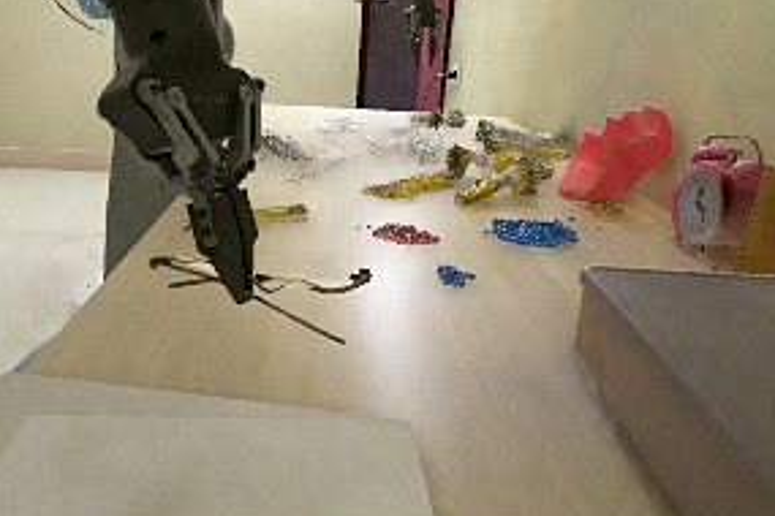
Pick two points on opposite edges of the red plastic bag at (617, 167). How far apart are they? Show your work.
True size ≈ 9.3 cm
Edges: (605, 125), (624, 192)
Apparent size = √((624 - 605)² + (192 - 125)²) = 70 px
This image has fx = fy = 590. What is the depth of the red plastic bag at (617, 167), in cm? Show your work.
Depth = focal length · true size / apparent size = 590 · 9.3 / 70 = 78.4 cm
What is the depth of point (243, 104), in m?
0.318
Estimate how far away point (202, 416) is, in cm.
30.7
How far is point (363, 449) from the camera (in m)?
0.290
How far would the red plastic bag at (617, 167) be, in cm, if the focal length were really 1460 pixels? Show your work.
Depth = focal length · true size / apparent size = 1460 · 9.3 / 70 = 194.0 cm
